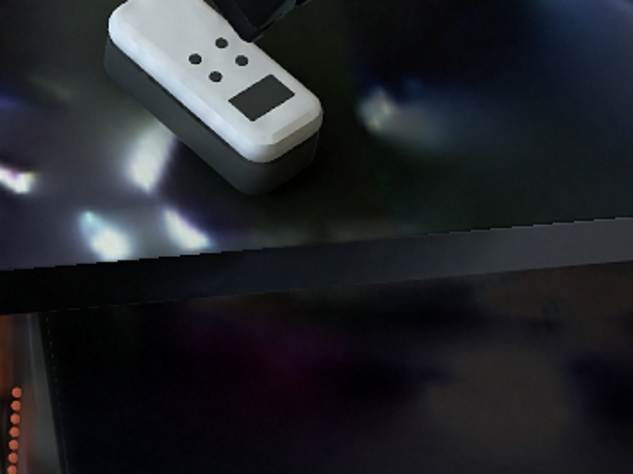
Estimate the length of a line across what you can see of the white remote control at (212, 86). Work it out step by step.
Physical size: about 8.3 cm
Edges: (120, 5), (304, 168)
Size in pixels = sqrt((304 - 120)^2 + (168 - 5)^2) = 246 px
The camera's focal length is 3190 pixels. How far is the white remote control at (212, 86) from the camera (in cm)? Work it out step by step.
Distance from the camera = focal length * physical size / size in pixels = 3190 * 8.3 / 246 = 107.6 cm
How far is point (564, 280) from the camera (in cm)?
158.2
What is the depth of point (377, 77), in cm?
110.1
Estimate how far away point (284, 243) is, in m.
1.05
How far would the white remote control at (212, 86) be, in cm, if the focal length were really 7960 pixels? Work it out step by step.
Distance from the camera = focal length * physical size / size in pixels = 7960 * 8.3 / 246 = 268.6 cm
